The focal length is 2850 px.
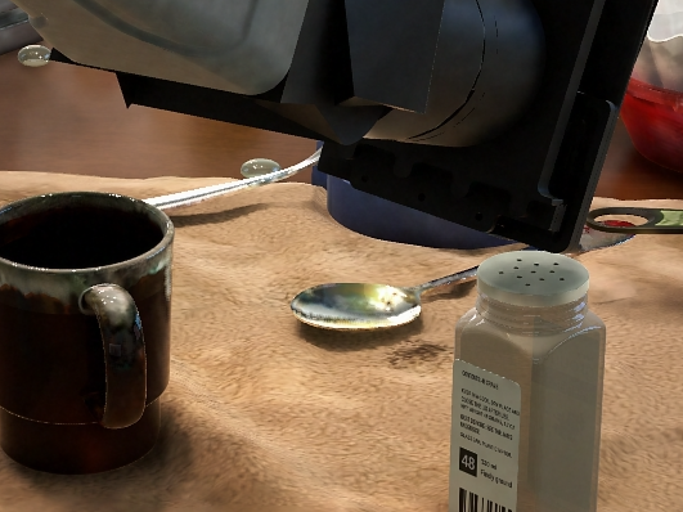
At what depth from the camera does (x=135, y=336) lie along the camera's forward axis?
1004 mm

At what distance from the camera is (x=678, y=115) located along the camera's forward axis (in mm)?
1333

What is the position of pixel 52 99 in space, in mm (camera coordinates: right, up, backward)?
(-147, 79, -1443)

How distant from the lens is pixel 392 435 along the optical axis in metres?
1.092

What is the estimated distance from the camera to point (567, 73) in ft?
2.850

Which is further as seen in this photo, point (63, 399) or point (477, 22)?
point (63, 399)

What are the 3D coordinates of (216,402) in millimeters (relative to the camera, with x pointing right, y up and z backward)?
(-49, -57, -1116)

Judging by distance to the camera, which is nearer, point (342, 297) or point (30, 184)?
point (342, 297)

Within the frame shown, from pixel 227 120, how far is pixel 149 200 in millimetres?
541

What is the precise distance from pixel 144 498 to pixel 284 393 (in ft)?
0.321

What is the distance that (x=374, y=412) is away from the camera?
110.8 centimetres

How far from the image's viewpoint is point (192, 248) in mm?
1249

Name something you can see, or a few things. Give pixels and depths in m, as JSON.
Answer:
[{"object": "shaker", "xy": [534, 369], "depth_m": 0.969}, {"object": "dark brown mug", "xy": [62, 351], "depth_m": 1.032}, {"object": "metal spoon", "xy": [364, 306], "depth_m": 1.199}]

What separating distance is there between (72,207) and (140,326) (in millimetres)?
94

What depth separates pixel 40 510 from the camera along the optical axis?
1.037 m

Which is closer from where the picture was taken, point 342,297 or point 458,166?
point 458,166

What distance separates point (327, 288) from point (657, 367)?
0.145 m

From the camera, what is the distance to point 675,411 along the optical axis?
1.116 m
